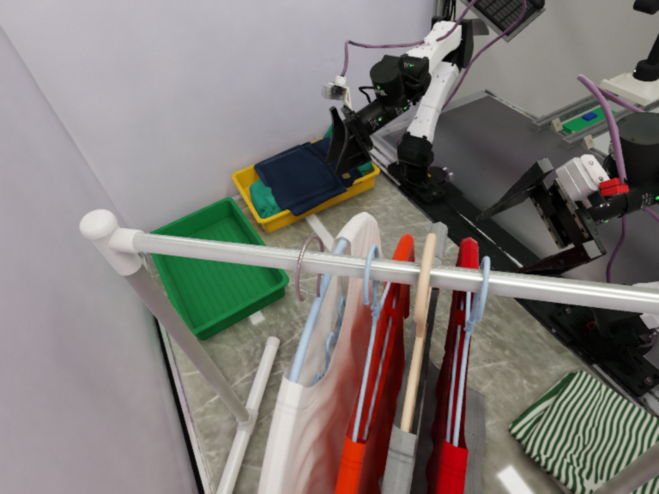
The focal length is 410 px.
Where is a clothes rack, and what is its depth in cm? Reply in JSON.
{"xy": [102, 223], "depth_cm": 35.5}
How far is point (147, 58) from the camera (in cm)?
94.2
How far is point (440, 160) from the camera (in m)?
1.241
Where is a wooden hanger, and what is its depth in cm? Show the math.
Position in the image: (409, 397)
Edge pixels: (404, 431), (433, 233)
Apparent size = √((433 - 404)² + (431 - 233)²) = 200 px
Real size ≈ 16.0 cm
Distance from the camera = focal length · real size / apparent size = 410 · 16.0 / 200 = 32.8 cm
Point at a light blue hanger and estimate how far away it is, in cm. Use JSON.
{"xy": [312, 319], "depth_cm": 36.4}
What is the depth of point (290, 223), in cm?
113.1
